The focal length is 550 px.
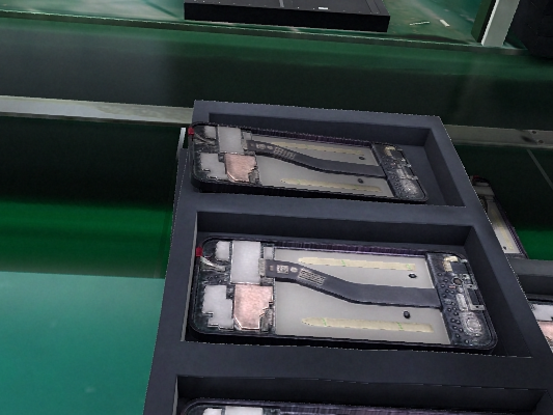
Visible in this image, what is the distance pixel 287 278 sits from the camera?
0.330 metres

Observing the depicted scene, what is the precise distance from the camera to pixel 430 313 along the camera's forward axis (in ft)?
1.050

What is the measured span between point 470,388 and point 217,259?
0.153 metres

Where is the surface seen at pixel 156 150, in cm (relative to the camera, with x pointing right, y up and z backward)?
(-16.3, 7.6, -74.2)

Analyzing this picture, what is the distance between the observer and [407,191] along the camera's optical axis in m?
0.395

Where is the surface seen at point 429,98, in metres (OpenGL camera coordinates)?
(0.254, 0.183, -0.929)

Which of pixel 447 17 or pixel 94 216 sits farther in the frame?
pixel 447 17

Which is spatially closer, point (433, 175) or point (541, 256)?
point (433, 175)

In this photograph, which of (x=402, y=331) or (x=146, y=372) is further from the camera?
(x=146, y=372)

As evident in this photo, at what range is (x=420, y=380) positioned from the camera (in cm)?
26.8

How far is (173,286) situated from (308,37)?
2.807 feet

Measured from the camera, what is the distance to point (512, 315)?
306 millimetres

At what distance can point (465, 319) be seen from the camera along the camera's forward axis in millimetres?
315

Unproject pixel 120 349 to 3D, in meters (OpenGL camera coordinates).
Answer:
(-0.139, -0.126, -0.488)

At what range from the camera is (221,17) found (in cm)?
104.8

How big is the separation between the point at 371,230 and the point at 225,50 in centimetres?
71.9

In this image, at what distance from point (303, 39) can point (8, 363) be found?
31.46 inches

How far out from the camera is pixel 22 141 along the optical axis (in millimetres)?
728

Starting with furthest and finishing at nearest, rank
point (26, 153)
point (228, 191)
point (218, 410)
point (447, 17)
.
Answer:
point (447, 17)
point (26, 153)
point (228, 191)
point (218, 410)

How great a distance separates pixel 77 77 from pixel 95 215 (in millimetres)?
338

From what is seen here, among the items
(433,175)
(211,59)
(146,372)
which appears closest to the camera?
(433,175)

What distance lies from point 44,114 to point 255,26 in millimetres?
459

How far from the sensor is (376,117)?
1.483 ft
